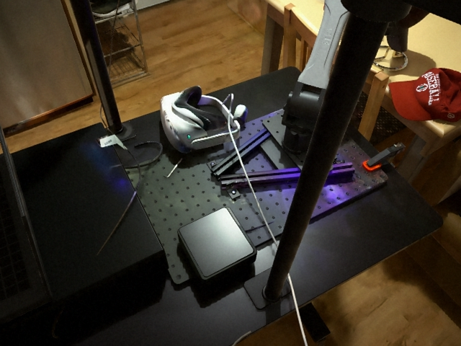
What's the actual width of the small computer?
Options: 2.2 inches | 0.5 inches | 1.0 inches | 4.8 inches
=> 4.8 inches
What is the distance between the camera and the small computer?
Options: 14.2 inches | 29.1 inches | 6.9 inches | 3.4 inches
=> 29.1 inches
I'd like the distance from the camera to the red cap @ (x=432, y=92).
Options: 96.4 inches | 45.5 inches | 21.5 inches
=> 45.5 inches
